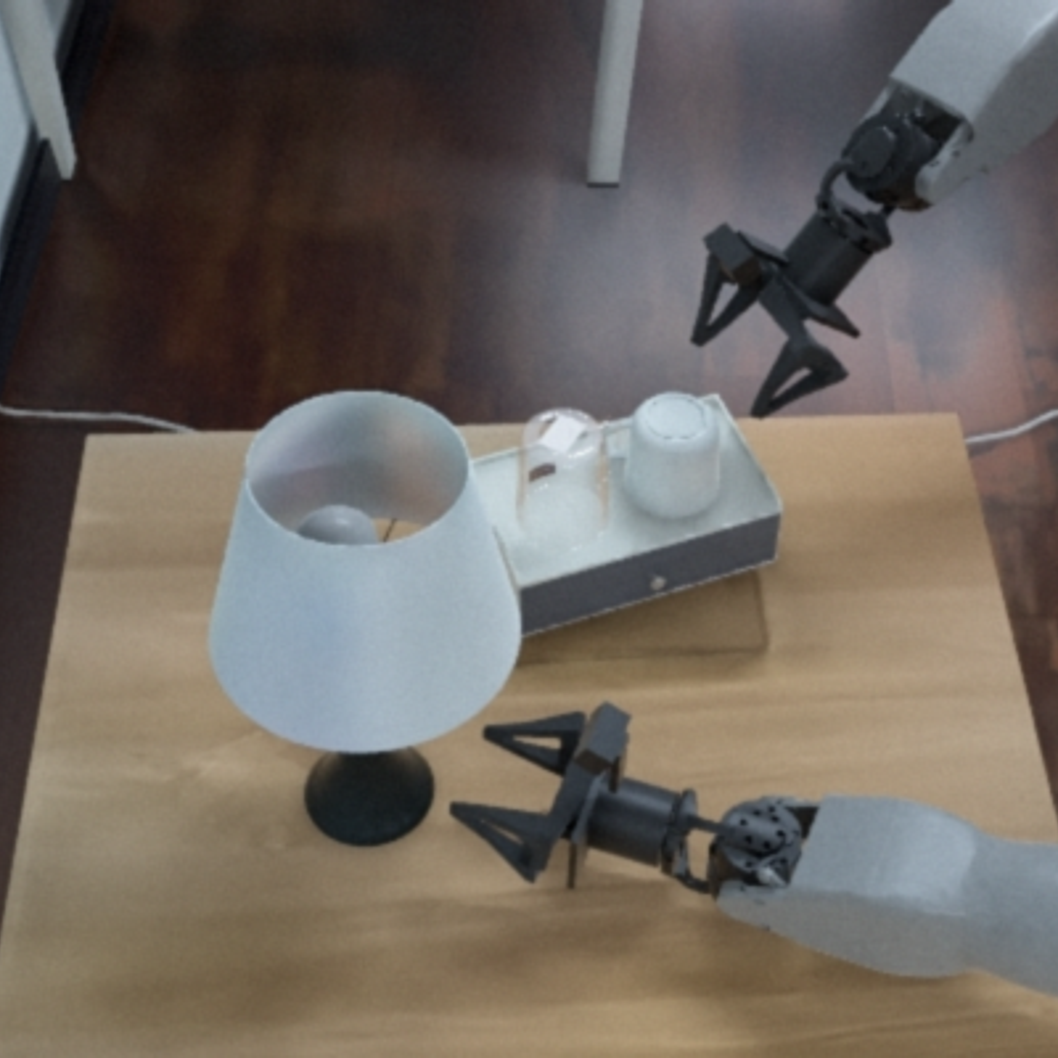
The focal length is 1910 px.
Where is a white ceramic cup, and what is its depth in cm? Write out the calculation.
Position in the image: (662, 466)
Edges: (669, 394), (669, 517)
Apparent size = 517 - 394 = 123 px
Physical size ≈ 10.1 cm
Depth = focal length * physical size / apparent size = 1910 * 10.1 / 123 = 156.8 cm
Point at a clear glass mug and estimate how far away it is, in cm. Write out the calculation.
Position in the image: (575, 458)
Edges: (568, 549), (575, 410)
Apparent size = sqrt((575 - 568)^2 + (549 - 410)^2) = 139 px
Physical size ≈ 11.4 cm
Depth = focal length * physical size / apparent size = 1910 * 11.4 / 139 = 156.6 cm
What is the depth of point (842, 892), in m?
1.289
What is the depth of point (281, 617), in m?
1.208
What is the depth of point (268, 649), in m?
1.227
